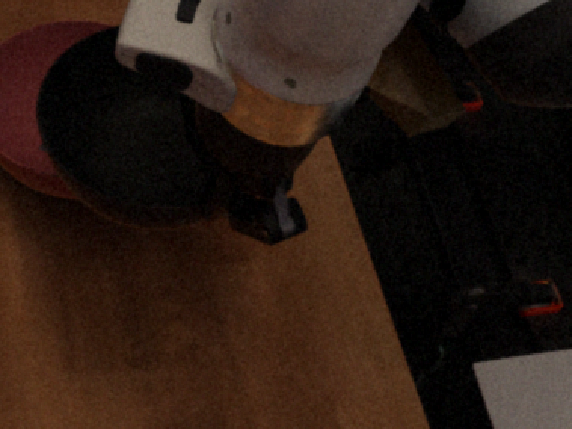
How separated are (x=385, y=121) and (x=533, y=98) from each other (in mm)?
513

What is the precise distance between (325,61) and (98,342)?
43.4 centimetres

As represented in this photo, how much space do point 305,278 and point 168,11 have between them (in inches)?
15.91

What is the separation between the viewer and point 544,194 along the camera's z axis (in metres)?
1.01

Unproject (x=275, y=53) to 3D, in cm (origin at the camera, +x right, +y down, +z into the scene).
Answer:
(-0.5, -7.6, 52.9)

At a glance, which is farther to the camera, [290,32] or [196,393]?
[196,393]

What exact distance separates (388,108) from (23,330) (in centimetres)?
39.1

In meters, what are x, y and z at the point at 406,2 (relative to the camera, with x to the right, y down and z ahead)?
(0.054, -0.094, 0.493)

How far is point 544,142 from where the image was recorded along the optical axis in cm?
104.9

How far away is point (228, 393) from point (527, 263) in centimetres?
29.0

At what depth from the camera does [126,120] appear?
2.840ft

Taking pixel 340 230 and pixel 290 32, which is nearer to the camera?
pixel 290 32

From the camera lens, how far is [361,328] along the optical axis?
92.4cm

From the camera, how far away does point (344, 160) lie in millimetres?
1102

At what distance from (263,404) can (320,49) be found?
0.43 m

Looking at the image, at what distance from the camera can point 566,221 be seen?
100.0cm

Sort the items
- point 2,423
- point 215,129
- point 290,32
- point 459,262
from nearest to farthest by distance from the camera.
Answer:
point 290,32 < point 215,129 < point 2,423 < point 459,262

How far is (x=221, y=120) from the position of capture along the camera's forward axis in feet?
2.01

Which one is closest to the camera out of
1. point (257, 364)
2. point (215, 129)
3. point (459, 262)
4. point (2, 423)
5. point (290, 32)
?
point (290, 32)

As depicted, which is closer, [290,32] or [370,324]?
[290,32]

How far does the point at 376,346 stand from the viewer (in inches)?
36.06

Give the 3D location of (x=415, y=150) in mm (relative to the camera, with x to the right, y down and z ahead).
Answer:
(121, -60, 1037)

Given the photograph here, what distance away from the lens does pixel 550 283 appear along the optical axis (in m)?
0.94
